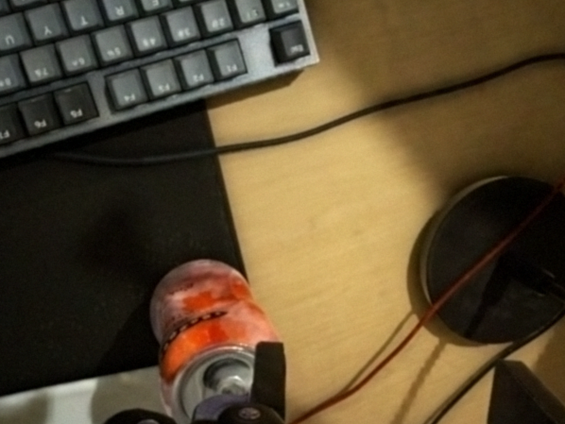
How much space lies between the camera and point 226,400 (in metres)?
0.13

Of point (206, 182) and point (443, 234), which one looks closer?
point (206, 182)

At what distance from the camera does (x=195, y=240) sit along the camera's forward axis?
37.9 cm

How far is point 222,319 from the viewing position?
28.5 cm

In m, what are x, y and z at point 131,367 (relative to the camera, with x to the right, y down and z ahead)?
(-0.099, 0.102, 0.389)

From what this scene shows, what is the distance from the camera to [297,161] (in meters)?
0.39

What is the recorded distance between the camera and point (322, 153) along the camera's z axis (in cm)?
38.8

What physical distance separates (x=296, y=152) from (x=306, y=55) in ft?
0.21

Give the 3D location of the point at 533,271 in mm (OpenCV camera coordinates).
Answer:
(161, 38, 381)

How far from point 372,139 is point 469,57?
8.4cm

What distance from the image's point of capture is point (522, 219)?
1.342 feet

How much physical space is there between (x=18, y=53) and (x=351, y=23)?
0.20 metres

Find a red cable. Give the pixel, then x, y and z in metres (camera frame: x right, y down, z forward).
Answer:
(477, 266), at (0.133, 0.037, 0.405)

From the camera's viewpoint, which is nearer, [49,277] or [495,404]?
[495,404]

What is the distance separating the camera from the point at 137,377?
378 mm

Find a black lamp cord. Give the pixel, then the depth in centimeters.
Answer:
[466,389], 44.4 centimeters

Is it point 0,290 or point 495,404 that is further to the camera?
point 0,290

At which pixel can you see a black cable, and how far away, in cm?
[350,116], 38.3 cm

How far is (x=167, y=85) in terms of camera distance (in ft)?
1.05
